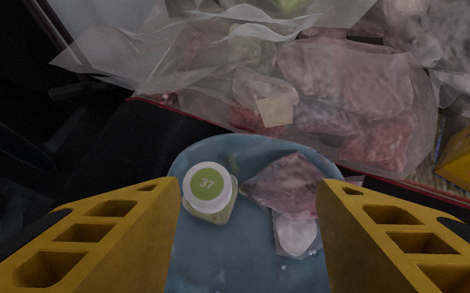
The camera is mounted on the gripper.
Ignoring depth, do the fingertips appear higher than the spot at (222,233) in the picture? Yes.
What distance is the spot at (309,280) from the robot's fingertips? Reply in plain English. Straight-line range from the fingertips to the spot at (309,280): 119 millimeters.
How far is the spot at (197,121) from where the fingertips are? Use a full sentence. The separation between the fingertips and the spot at (197,121) measures 156 millimeters.
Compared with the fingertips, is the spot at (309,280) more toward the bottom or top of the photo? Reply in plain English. The spot at (309,280) is closer to the bottom edge than the fingertips.
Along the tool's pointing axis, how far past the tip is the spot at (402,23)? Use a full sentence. Moving straight along its axis, the tool tip reaches the level of the spot at (402,23) after 168 millimeters.
